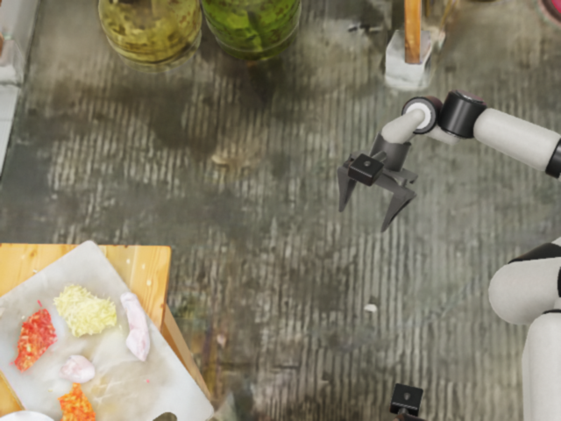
What's the depth of the spot at [111, 24] in this frame, in m? -> roughly 2.93 metres
What's the depth of the white cutting board at pixel [113, 373] in this frame, in m? -> roughly 1.85 metres
What's the depth of the spot at [56, 293] in this frame, in m? -> roughly 1.93 metres
What's the depth of the spot at [213, 16] in this frame, in m? -> roughly 2.92 metres
What's the depth of the spot at [470, 129] in this frame, in m? -> roughly 1.67 metres
